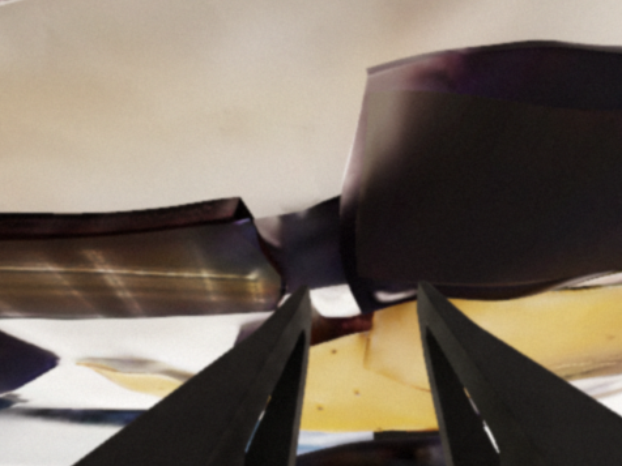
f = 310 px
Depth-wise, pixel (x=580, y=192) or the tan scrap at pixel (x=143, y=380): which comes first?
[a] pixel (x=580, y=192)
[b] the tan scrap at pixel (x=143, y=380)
[a]
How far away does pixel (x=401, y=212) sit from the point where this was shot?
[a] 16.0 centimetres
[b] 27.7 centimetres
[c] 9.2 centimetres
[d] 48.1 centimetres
[a]
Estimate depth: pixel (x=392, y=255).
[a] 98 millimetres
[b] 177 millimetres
[b]
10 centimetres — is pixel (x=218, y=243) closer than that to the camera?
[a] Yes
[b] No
[b]
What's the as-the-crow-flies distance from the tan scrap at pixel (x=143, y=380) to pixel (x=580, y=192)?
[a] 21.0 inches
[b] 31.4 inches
[a]
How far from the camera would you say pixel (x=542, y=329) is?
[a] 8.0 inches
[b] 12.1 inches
[a]
